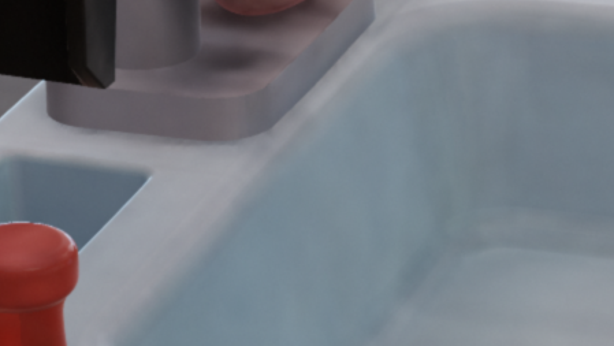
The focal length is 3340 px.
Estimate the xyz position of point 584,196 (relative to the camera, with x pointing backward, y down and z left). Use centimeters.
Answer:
(-78.6, 0.5, -6.5)

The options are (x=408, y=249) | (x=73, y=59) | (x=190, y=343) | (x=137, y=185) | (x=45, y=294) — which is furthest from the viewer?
(x=408, y=249)

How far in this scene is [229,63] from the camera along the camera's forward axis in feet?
2.387

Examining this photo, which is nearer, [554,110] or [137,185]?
[137,185]

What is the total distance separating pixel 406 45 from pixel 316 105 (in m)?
0.048

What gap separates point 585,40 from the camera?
775 millimetres

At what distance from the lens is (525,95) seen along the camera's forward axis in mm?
784

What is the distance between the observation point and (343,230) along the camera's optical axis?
29.00 inches

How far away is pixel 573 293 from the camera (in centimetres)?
76.4

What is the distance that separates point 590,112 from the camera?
2.558 feet

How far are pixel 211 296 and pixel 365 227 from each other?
3.29 inches

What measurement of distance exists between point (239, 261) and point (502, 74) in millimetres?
122

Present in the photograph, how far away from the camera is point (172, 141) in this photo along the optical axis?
71.5cm

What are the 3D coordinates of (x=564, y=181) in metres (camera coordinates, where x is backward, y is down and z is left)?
(-0.787, 0.002, -0.061)

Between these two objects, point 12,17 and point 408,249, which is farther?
point 408,249

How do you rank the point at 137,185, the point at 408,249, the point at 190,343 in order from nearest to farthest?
the point at 190,343 < the point at 137,185 < the point at 408,249

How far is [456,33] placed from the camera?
78.0cm

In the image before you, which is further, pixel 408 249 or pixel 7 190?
pixel 408 249

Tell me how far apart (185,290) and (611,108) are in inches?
6.10

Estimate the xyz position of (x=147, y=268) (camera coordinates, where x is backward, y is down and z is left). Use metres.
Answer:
(-0.657, 0.019, 0.031)

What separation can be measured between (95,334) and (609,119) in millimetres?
188

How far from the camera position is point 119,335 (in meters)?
0.636

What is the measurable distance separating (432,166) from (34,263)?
12.50 inches
